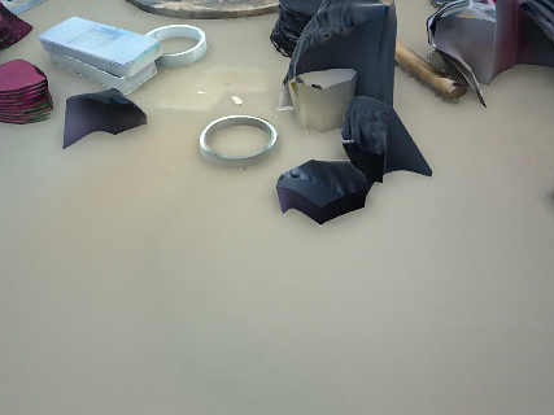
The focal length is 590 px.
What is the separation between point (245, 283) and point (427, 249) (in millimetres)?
173

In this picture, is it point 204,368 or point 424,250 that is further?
point 424,250

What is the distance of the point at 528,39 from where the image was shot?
0.750m

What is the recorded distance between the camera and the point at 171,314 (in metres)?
0.511

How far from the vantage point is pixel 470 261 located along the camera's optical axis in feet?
1.773

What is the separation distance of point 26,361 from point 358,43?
467 mm

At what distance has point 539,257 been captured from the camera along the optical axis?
54.1 cm

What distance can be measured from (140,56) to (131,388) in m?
0.440

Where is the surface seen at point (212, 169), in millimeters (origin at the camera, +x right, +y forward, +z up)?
(-72, 646, 42)

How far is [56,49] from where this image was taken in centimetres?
78.4

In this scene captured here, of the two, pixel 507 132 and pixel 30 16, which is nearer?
pixel 507 132

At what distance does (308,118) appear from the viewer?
2.239ft

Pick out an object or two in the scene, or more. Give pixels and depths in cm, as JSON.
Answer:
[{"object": "thin tape roll", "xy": [218, 123], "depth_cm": 68.7}, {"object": "plastic box", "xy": [107, 49], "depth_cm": 75.1}]

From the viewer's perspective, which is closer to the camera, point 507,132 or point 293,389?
point 293,389

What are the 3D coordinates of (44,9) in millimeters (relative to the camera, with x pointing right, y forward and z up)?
(-375, 940, 319)

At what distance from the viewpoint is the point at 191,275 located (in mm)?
541

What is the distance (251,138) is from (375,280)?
0.800 ft

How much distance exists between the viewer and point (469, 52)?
2.376ft
